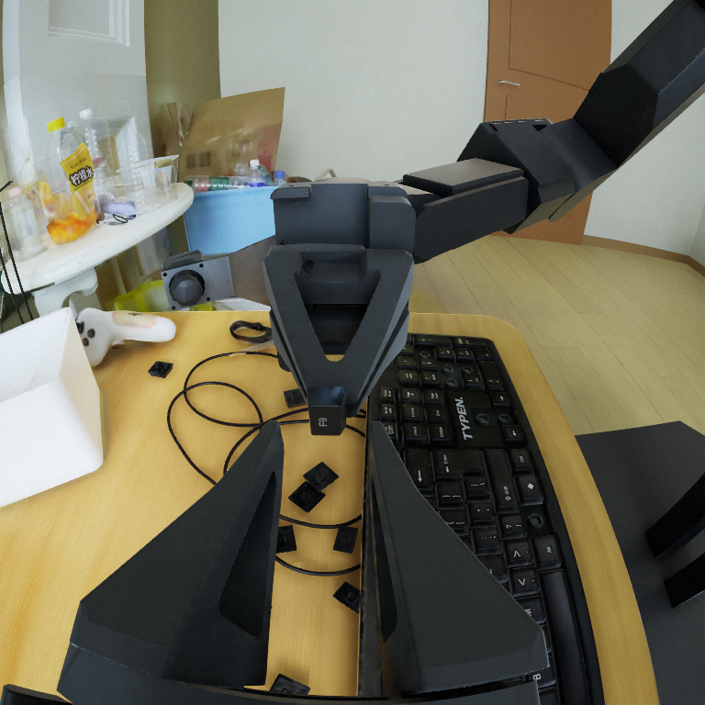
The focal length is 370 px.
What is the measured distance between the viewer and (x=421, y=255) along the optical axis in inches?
10.52

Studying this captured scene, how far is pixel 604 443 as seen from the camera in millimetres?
571

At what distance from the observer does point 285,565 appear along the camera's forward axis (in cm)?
18.4

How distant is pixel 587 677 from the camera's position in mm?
109

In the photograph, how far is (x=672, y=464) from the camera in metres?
0.509

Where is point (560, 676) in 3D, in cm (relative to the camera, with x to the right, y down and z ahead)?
(10.6, 16.4, 11.2)

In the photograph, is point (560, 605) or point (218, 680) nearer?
point (218, 680)

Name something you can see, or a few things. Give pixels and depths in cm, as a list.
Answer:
- white game controller (114, 326): 33.5 cm
- black cable (262, 423): 27.4 cm
- lemon drink container (70, 222): 43.1 cm

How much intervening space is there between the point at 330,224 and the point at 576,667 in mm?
266

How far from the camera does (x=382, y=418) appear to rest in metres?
0.263

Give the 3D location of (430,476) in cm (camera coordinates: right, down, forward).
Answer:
(4.9, 7.9, 22.1)

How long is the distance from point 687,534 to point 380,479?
0.595m

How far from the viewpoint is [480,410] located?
280 mm

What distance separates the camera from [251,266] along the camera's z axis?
19.3 cm

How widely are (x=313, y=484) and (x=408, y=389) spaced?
10.5 cm

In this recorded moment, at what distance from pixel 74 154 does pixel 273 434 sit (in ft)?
1.929

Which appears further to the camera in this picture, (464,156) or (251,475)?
(464,156)

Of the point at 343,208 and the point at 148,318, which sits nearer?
the point at 343,208
